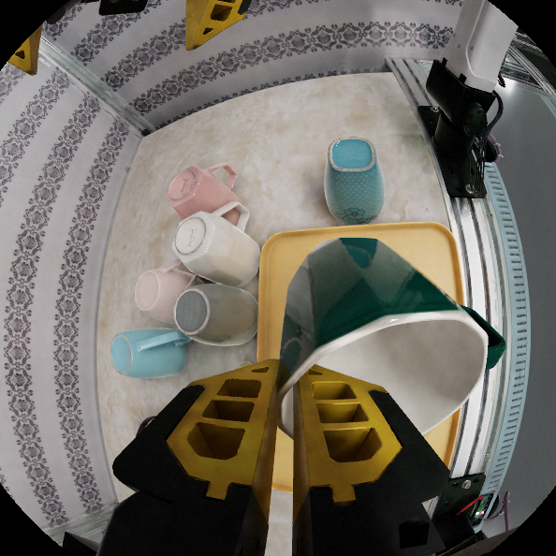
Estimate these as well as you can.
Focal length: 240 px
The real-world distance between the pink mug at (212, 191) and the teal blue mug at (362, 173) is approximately 18.6cm.
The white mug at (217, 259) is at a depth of 26.0cm.
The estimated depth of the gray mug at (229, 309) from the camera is 25.9cm.
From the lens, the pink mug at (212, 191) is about 28.7cm away.
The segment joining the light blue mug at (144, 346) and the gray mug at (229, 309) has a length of 13.8cm.
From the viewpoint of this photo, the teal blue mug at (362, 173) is 21.4cm away.
